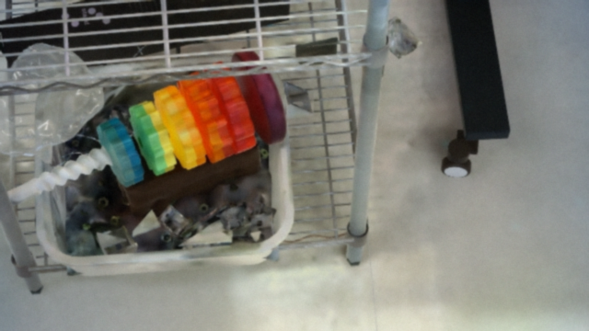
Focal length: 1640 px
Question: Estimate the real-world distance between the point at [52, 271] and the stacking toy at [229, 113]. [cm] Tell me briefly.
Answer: Just about 40 centimeters.

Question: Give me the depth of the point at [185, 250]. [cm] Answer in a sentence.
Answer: I'd say 231 centimeters.

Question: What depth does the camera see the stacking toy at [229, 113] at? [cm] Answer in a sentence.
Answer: The camera is 229 centimeters from the stacking toy at [229, 113].

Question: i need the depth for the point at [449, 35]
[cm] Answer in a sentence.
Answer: I'd say 266 centimeters.

